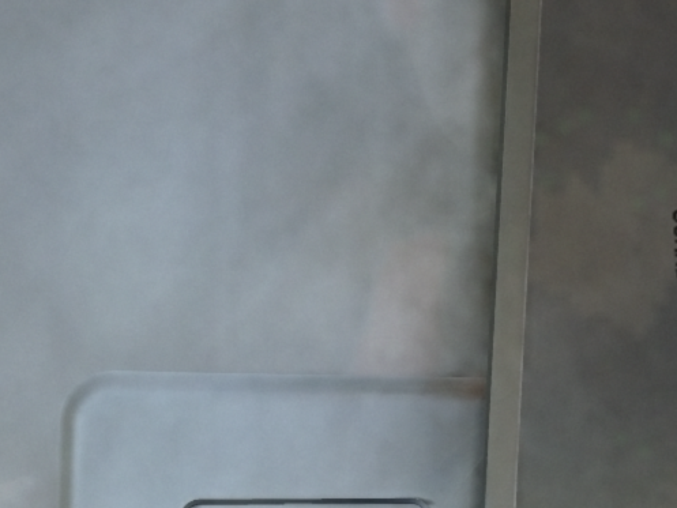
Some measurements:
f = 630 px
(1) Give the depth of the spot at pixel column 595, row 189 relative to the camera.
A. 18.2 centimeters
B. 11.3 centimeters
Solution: A.
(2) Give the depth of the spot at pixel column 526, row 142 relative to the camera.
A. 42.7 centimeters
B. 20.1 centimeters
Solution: B.
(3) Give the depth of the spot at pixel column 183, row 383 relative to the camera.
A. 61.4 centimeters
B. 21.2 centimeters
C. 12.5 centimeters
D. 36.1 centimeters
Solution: B.
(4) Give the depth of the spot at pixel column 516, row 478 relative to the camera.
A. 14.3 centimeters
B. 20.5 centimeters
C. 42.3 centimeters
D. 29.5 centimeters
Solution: B.
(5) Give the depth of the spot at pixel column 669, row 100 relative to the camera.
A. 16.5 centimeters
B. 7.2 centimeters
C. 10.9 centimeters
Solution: A.
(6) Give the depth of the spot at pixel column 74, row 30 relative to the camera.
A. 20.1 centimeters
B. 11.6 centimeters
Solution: A.
